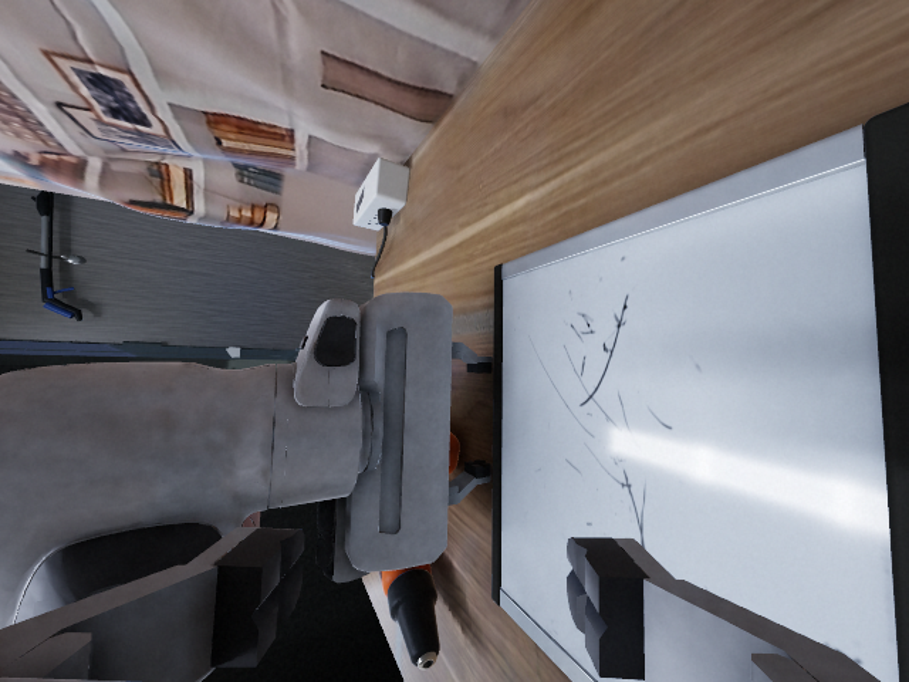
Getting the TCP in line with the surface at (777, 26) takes 142 mm to the right and 191 mm up.
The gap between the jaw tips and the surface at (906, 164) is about 182 mm.
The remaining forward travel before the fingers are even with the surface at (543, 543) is 150 mm.
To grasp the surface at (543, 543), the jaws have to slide right.
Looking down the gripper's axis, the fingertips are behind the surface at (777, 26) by 46 mm.
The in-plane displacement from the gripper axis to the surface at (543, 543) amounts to 65 mm to the right and 75 mm down.
